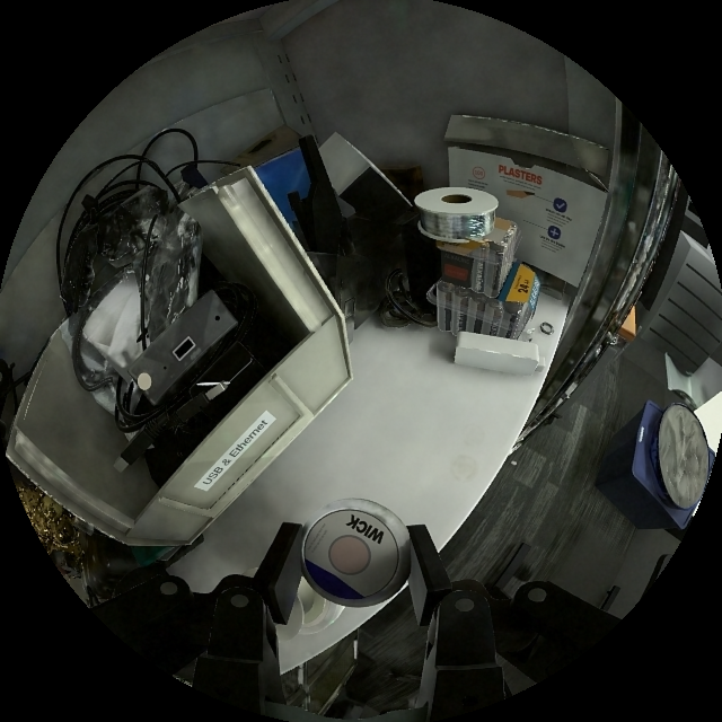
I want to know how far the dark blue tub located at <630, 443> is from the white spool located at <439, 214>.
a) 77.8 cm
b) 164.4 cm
b)
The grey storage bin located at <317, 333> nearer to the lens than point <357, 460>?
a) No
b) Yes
b)
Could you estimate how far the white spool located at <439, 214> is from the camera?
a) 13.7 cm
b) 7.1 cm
a)
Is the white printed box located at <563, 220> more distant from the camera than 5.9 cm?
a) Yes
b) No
a)
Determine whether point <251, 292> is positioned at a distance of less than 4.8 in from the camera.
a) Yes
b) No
b)
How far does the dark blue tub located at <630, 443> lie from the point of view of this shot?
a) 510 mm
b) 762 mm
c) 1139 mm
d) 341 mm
b)
